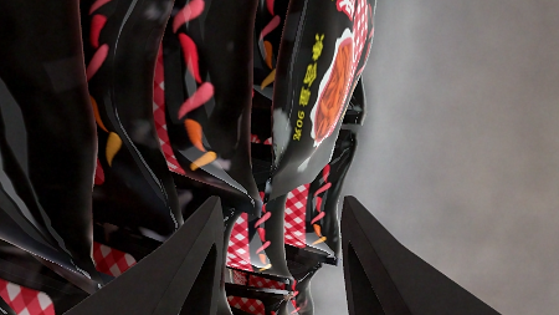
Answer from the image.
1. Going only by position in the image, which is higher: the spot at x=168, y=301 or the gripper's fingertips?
The gripper's fingertips.
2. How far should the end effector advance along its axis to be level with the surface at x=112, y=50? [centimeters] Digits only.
1.6
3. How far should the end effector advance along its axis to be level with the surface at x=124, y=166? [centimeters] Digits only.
1.1
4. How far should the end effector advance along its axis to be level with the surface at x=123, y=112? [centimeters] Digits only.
1.4
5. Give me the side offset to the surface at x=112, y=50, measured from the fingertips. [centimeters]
left: 5.3
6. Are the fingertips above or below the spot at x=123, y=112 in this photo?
Below.
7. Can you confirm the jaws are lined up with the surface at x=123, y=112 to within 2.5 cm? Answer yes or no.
No.
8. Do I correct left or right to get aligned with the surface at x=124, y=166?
left
